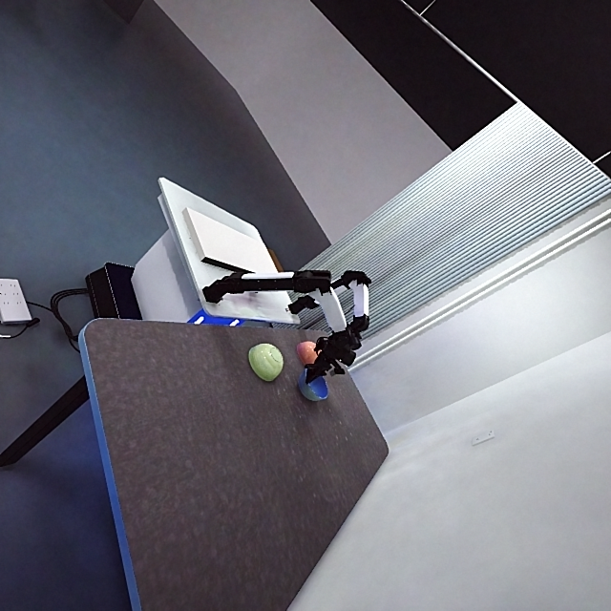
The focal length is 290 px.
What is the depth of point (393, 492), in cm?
102.7
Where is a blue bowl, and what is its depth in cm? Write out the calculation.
Location: (319, 389)
Endpoints: (298, 379), (328, 394)
Apparent size = √((328 − 298)² + (394 − 379)²) = 34 px
Physical size ≈ 14.9 cm
Depth = focal length × physical size / apparent size = 290 × 14.9 / 34 = 127.1 cm
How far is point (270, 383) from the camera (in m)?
1.091
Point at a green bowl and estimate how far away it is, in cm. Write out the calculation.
Location: (261, 364)
Endpoints: (252, 347), (278, 373)
Apparent size = √((278 − 252)² + (373 − 347)²) = 37 px
Physical size ≈ 13.9 cm
Depth = focal length × physical size / apparent size = 290 × 13.9 / 37 = 108.9 cm
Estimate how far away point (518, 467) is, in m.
0.754
